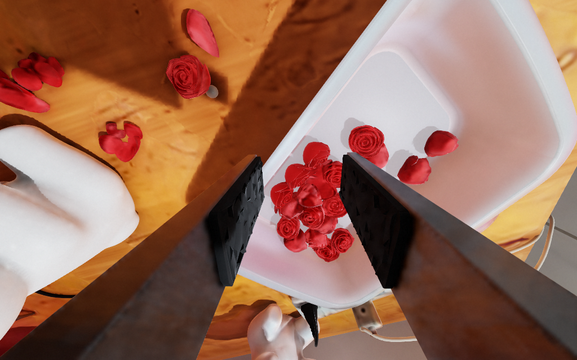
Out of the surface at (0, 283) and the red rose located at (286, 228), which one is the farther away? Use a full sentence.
In terms of distance to the camera, between the surface at (0, 283) and the red rose located at (286, 228) the larger belongs to the red rose located at (286, 228).
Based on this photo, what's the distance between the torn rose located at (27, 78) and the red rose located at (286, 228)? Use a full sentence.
The torn rose located at (27, 78) and the red rose located at (286, 228) are 0.264 m apart.
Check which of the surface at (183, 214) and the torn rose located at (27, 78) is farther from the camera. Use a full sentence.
Of the surface at (183, 214) and the torn rose located at (27, 78), the more distant from the viewpoint is the torn rose located at (27, 78).
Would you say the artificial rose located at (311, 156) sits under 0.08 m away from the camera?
No.
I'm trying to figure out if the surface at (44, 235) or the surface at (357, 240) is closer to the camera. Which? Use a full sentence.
Checking the surface at (44, 235) against the surface at (357, 240), the one with less depth is the surface at (44, 235).
